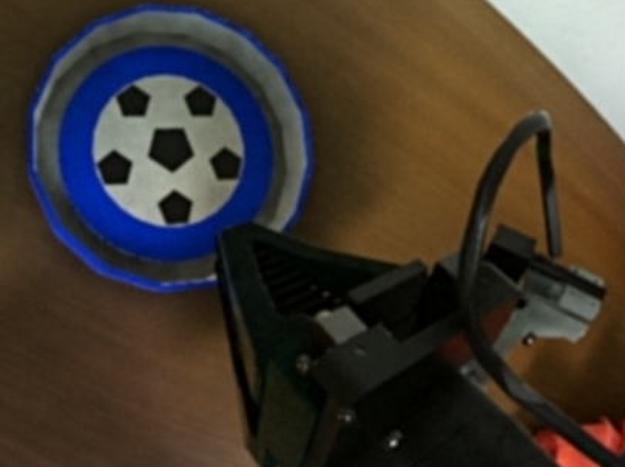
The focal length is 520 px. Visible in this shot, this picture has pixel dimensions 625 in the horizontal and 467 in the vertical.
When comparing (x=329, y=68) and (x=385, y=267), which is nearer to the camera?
(x=385, y=267)

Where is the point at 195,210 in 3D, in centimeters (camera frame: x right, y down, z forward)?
(-5.4, -1.0, 23.5)

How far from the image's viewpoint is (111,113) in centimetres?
22.0

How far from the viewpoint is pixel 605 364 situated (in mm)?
397

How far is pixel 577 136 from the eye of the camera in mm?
406

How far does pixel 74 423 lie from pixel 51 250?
7.8 cm

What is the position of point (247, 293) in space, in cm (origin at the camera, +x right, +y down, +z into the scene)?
(-2.0, 1.9, 16.3)

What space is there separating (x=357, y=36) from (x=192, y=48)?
10.7 cm

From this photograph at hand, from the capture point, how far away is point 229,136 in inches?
9.71

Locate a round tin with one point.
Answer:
(289, 113)

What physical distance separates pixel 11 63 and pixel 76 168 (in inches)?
2.45

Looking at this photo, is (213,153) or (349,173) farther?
(349,173)

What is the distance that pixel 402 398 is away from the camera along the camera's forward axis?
0.12 metres

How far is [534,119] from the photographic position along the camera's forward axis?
123 millimetres

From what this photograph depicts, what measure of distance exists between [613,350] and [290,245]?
362 millimetres

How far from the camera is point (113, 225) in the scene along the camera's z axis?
0.711 ft

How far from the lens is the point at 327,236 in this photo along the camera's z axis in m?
0.28

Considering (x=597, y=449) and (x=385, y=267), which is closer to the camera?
(x=597, y=449)
